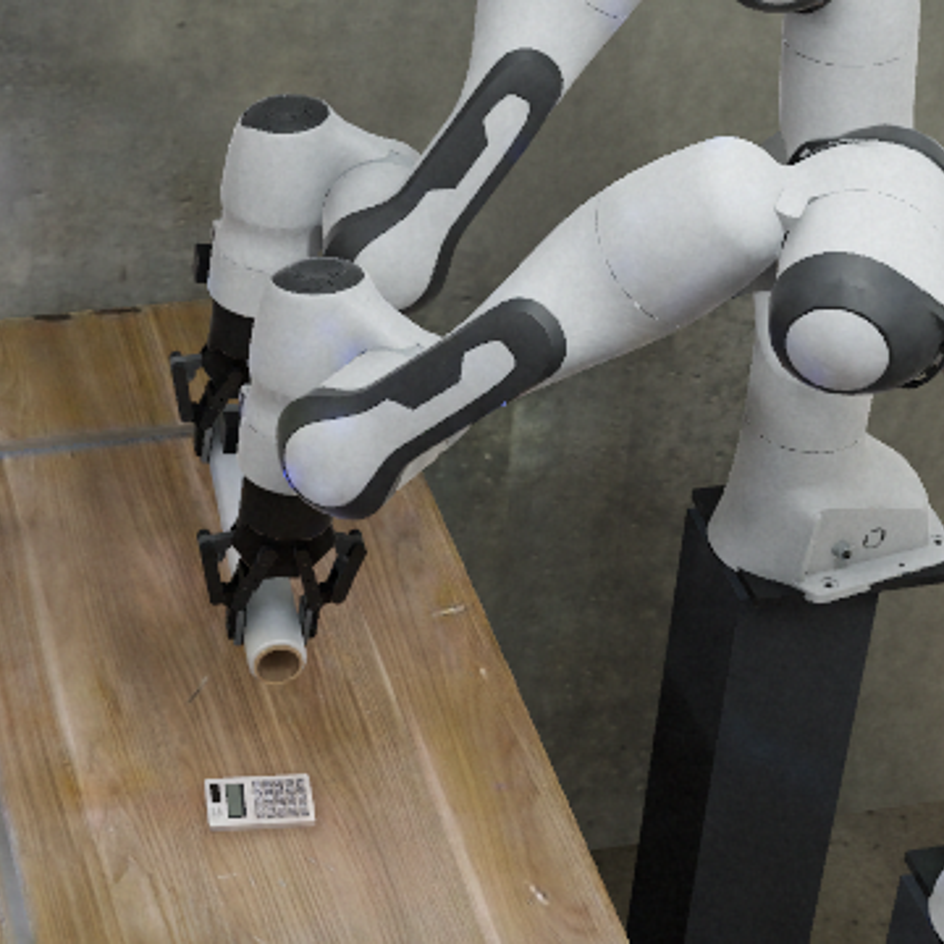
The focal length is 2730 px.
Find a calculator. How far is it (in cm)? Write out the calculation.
Location: (263, 811)
Opposite edges: (207, 805), (311, 800)
Span in the image = sqrt((311 - 207)**2 + (805 - 800)**2) = 104 px
Actual span ~ 8.4 cm
Depth = focal length * actual span / span in the image = 2730 * 8.4 / 104 = 220.5 cm
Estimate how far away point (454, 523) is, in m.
3.090
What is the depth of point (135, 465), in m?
2.587
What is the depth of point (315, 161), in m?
2.215
